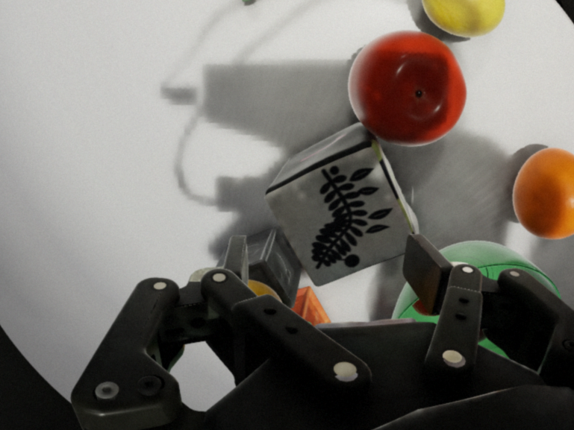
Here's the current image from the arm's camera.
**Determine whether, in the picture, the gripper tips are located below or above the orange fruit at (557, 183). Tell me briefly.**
In the picture, the gripper tips are below the orange fruit at (557, 183).

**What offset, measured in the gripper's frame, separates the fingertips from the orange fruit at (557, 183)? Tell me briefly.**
Move the gripper 174 mm to the right, 26 mm up and 32 mm forward.

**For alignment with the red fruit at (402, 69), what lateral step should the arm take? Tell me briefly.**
Roughly 47 mm to the right.

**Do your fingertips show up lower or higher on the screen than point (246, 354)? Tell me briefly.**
The fingertips are higher in the photo.

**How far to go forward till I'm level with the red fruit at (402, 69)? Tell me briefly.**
About 38 mm, forward only.

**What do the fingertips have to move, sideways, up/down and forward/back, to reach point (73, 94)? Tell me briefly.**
Move the gripper 214 mm to the left, 75 mm up and 178 mm forward.

